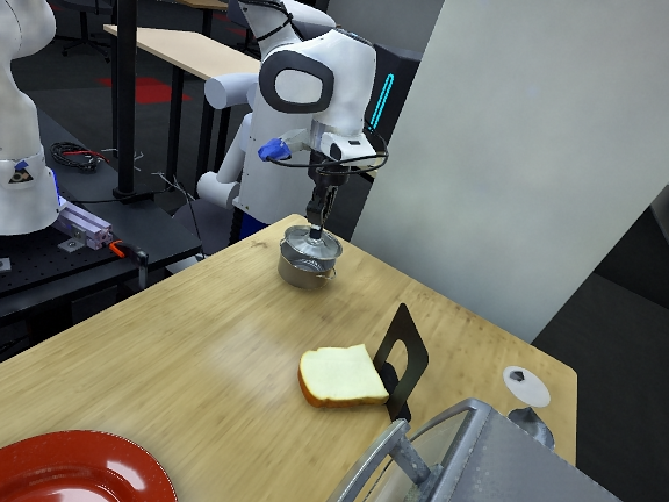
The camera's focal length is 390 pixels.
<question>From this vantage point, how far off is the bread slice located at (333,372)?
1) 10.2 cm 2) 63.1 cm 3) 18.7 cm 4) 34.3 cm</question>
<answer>2) 63.1 cm</answer>
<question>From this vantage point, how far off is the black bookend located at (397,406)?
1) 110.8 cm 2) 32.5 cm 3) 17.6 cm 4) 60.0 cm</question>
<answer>4) 60.0 cm</answer>
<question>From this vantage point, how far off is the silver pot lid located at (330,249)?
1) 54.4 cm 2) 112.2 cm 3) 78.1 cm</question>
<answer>3) 78.1 cm</answer>
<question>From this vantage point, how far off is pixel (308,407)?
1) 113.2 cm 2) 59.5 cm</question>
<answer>2) 59.5 cm</answer>
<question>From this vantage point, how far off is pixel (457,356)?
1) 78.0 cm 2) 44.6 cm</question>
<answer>1) 78.0 cm</answer>
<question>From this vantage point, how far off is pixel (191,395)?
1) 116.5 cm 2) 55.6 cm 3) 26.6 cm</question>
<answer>2) 55.6 cm</answer>
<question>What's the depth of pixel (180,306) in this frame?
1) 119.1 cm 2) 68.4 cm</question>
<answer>2) 68.4 cm</answer>
